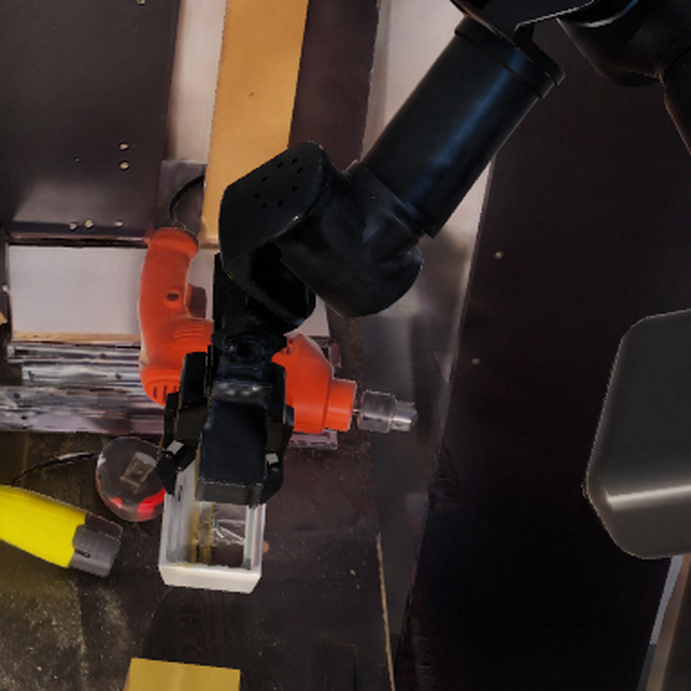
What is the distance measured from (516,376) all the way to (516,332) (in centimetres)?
5.1

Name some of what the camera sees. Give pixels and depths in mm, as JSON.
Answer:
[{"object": "red-black tape measure", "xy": [123, 491], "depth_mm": 2271}]

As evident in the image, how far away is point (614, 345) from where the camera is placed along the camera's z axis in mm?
2584

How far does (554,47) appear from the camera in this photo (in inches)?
93.45

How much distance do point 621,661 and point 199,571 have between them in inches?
32.33

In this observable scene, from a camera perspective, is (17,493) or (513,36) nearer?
(513,36)

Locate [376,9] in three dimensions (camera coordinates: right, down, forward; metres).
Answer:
(0.026, -0.286, 2.402)

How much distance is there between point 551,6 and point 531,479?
846 millimetres

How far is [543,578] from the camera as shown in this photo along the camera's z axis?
2763mm

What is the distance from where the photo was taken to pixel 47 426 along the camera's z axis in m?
2.339

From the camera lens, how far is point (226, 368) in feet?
6.648

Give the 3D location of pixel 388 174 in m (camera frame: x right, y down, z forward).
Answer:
(0.030, -0.120, 1.969)

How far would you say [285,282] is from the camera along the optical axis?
78.64 inches

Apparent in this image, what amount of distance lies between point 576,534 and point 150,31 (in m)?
0.694

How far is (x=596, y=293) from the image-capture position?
254.4 centimetres

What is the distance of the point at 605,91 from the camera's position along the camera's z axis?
240.6 cm

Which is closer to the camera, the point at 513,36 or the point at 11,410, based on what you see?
the point at 513,36

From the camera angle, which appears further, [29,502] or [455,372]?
[455,372]
